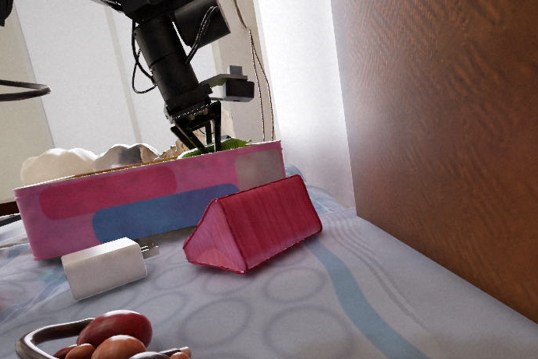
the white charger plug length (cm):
7
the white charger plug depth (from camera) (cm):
25
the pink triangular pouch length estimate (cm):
11
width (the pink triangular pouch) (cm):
5
